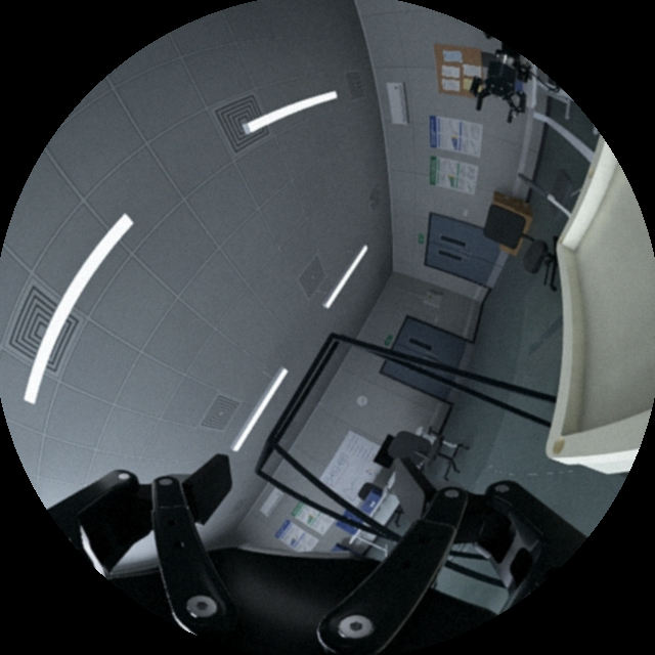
How far off is the point at [136, 238] from whoever took this picture, in inches? Return JSON.
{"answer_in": 47.8}
Which is closest to the camera between the point at [280, 433] and the point at [331, 495]? Return JSON.
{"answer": "point at [331, 495]"}
Is the camera more than 2.1 in away from the point at [224, 485]? Return JSON.
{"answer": true}
Taking 30 in as the threshold, is the point at [136, 264] beyond it from the camera? Return JSON.
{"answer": true}
I'd like the distance from the camera to the point at [300, 565]. Use inches. Return JSON.
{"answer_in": 1.3}
Is the point at [121, 256] nearer than 20 in to the camera or not? Return JSON.
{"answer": false}
What is the Euclidean distance between the point at [280, 433] and the point at [300, 565], in inches? Return JSON.
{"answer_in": 52.1}
distance from the point at [136, 238] to the point at [224, 485], in inches? Return JSON.
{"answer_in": 75.7}
